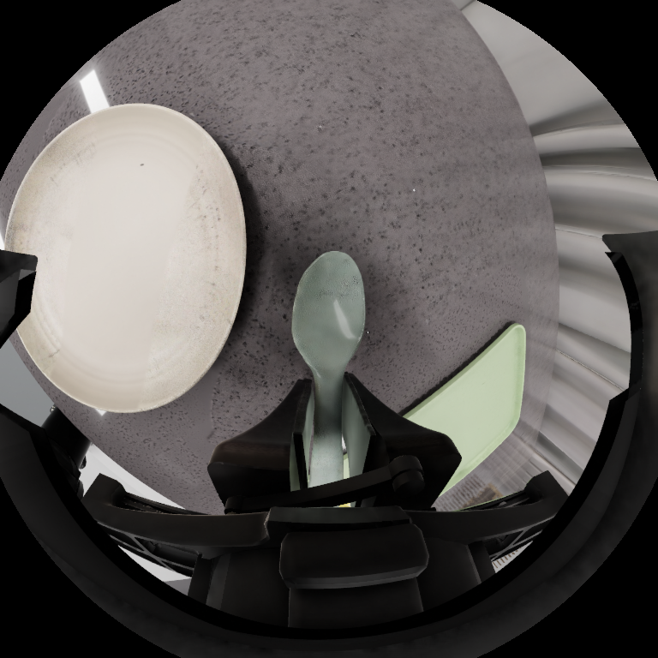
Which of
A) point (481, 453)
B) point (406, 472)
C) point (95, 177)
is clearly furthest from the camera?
point (481, 453)

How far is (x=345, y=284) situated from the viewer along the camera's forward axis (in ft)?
0.342

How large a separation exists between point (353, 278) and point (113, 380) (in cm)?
17.7

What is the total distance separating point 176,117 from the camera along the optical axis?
8.0cm

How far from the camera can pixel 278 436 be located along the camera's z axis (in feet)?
0.213

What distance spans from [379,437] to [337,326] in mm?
60

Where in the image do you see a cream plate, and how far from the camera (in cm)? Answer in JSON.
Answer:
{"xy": [152, 296], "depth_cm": 13.0}

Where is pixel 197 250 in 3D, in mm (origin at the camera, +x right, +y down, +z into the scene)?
(-79, -47, 130)

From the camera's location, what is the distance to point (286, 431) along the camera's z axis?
2.74 inches

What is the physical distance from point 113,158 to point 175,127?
52 mm

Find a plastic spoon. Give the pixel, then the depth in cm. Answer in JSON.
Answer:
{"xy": [330, 347], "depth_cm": 11.2}

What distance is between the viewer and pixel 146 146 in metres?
0.092

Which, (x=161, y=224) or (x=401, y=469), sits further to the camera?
(x=161, y=224)

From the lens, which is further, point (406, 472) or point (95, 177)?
point (95, 177)

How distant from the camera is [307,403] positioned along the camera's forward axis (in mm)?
95

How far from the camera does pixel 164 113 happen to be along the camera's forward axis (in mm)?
77

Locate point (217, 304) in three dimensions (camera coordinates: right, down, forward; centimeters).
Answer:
(-6.6, -1.5, 13.7)

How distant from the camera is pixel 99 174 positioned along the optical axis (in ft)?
0.290

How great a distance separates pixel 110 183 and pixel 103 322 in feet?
0.307
